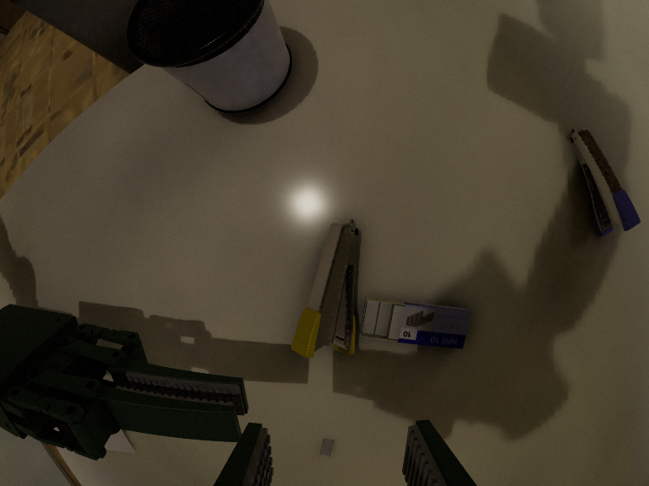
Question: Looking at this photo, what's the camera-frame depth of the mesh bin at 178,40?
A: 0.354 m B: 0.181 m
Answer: B

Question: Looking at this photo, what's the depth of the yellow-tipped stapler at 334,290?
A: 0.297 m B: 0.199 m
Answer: B

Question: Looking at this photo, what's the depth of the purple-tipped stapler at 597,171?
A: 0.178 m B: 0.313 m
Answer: A

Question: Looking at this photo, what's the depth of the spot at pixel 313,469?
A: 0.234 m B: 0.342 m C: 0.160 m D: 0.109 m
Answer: A

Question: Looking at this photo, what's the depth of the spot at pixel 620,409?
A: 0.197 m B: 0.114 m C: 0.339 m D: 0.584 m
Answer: A

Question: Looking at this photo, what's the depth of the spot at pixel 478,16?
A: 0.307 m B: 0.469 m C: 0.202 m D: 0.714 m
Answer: C

